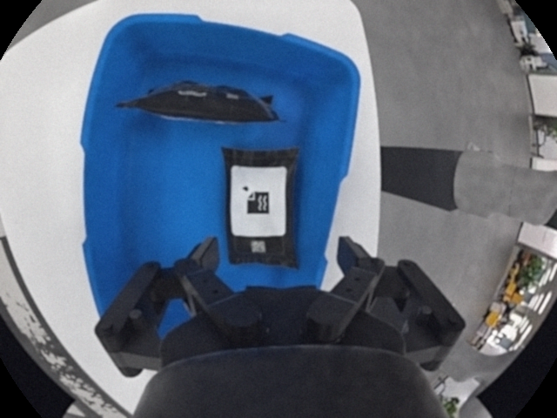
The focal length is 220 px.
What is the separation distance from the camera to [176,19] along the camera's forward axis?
0.115 metres

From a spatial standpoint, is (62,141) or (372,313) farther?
(372,313)

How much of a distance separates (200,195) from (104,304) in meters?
0.161

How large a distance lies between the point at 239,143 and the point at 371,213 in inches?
8.45

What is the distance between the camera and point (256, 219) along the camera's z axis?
0.219 metres

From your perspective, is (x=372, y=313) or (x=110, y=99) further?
(x=372, y=313)

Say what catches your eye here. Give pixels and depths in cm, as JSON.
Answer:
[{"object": "black package", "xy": [265, 195], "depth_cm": 21.4}]

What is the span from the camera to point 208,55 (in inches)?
6.73

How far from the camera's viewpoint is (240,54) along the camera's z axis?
0.564 ft

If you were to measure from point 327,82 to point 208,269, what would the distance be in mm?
213

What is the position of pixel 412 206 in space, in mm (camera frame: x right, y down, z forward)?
(1081, -18, 1532)

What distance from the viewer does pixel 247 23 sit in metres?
0.192

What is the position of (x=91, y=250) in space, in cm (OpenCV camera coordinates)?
(-16.7, 3.7, 14.2)

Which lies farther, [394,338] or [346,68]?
[346,68]

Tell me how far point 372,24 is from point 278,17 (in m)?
1.514

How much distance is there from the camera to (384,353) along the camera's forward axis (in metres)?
0.029

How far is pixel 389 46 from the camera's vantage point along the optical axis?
44.30 inches

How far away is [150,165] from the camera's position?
0.202 meters
